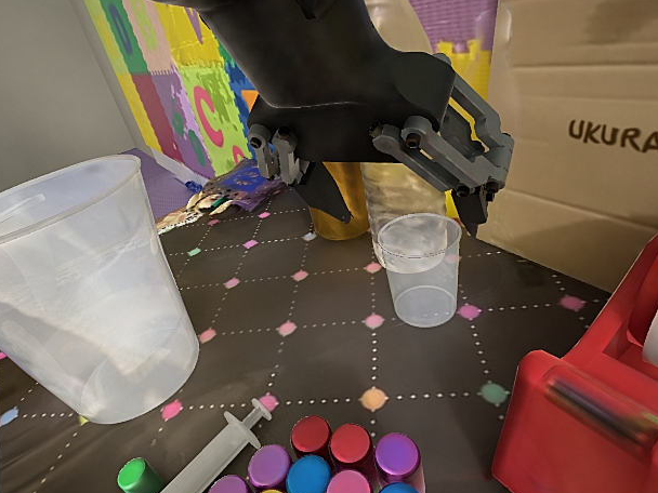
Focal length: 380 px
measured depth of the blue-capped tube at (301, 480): 14 centimetres.
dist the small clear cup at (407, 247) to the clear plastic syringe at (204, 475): 20 centimetres.
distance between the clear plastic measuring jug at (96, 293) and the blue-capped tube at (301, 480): 15 centimetres.
